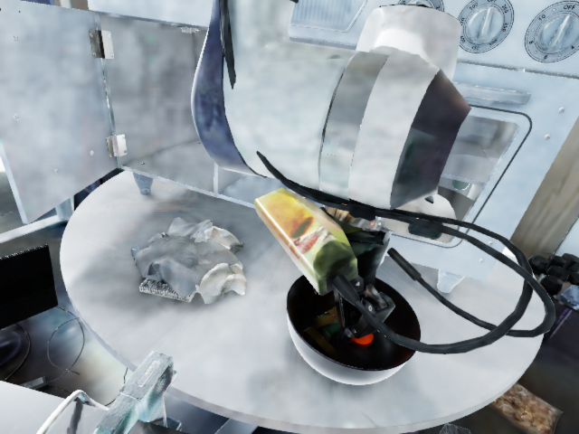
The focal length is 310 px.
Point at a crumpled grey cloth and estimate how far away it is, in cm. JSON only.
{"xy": [185, 248], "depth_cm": 46.7}
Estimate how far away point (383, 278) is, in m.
0.571
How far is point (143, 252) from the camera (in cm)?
51.6
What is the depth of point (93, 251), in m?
0.537
